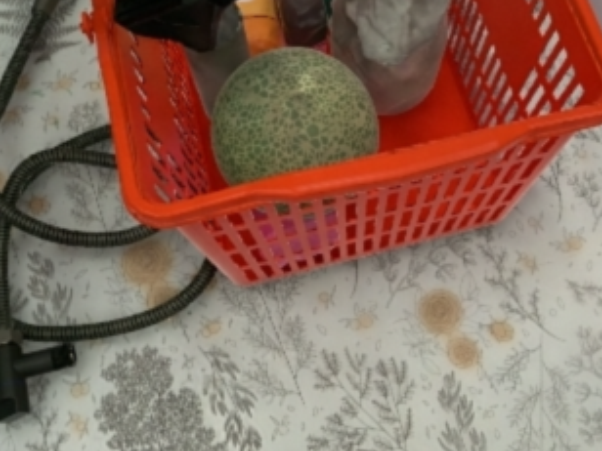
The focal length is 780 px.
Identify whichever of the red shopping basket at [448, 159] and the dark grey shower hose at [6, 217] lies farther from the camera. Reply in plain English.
The dark grey shower hose is deeper.
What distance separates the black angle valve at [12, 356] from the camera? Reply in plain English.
Roughly 65.8 cm.
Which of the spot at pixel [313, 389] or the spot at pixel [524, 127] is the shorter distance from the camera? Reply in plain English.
The closer one is the spot at pixel [524, 127].
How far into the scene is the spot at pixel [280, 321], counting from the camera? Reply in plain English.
I'd estimate 68.5 cm.
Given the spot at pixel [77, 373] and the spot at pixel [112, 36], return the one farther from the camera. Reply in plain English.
That would be the spot at pixel [77, 373].
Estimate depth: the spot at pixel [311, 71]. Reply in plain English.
The spot at pixel [311, 71] sits about 54.9 cm away.
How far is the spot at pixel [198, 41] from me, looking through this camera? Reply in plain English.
I'd estimate 55.4 cm.
